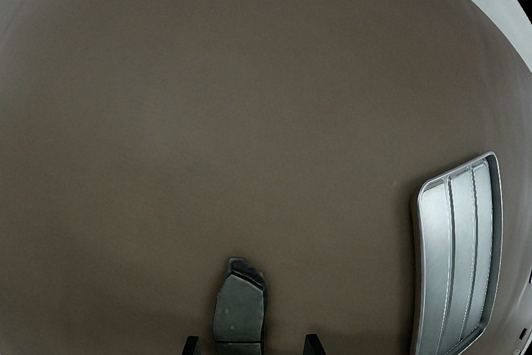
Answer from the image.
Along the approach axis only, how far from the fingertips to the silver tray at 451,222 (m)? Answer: approximately 0.01 m
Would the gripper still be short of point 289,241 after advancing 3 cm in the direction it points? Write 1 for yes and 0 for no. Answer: 0
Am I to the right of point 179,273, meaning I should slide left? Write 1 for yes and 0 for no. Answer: 1
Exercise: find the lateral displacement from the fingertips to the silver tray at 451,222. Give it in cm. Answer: right 18 cm
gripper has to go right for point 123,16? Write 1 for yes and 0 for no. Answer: 0
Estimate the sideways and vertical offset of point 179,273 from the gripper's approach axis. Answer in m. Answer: left 0.05 m / up 0.05 m
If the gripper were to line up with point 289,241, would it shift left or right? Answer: right
